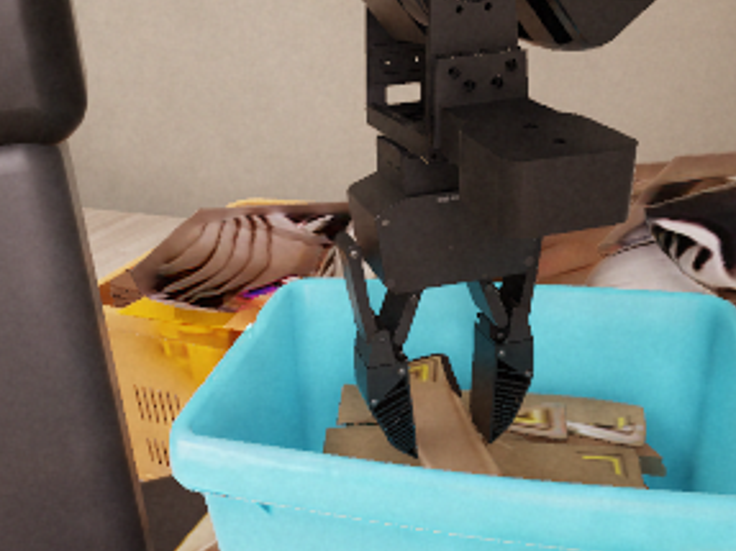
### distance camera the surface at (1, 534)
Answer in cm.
57.1

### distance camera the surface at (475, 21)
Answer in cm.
28.0

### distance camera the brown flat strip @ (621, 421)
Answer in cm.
48.2

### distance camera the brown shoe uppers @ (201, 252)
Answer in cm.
109.2

